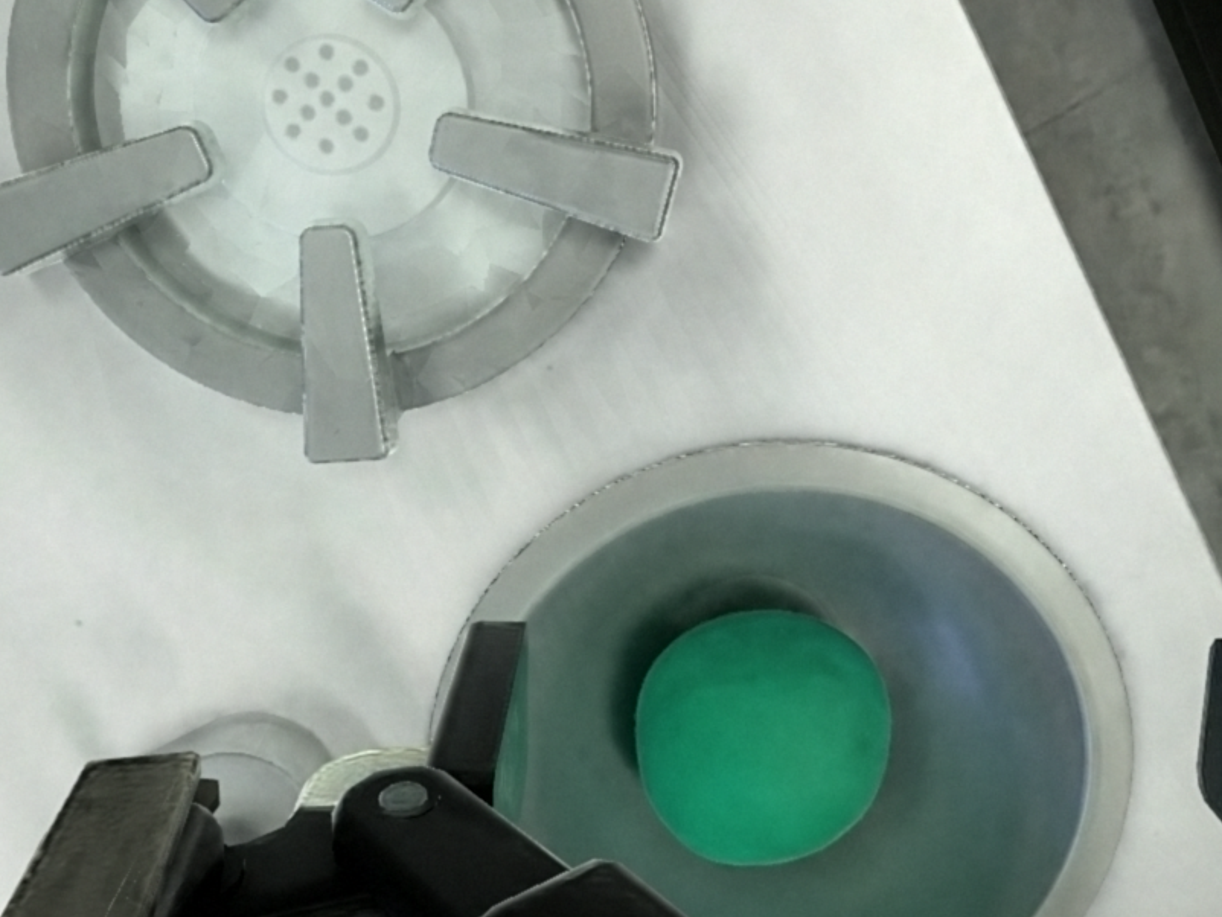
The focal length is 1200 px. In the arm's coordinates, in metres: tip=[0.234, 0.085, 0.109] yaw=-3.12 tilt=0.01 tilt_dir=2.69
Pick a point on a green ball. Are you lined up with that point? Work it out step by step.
Green ball: pixel (803, 763)
Going straight down, the gripper lands at: (761, 435)
Error right in the image ≈ 0.013 m
Error up in the image ≈ -0.081 m
Image right, in the arm's axes = (cos(yaw), sin(yaw)) = (cos(-3.12), sin(-3.12)) = (-1.000, -0.022)
Image up, in the arm's axes = (-sin(yaw), cos(yaw)) = (0.022, -1.000)
Move = error right · image right + error up · image up = 0.013 · (-1.000, -0.022) + (-0.081) · (0.022, -1.000) = (-0.015, 0.081) m
New position = tip + move = (0.234, 0.085) + (-0.015, 0.081) = (0.219, 0.166) m
Length of the move = √((-0.015)² + 0.081²) = 0.082 m
Lined up (within 0.02 m)? 0.082 ≥ 0.02, so no
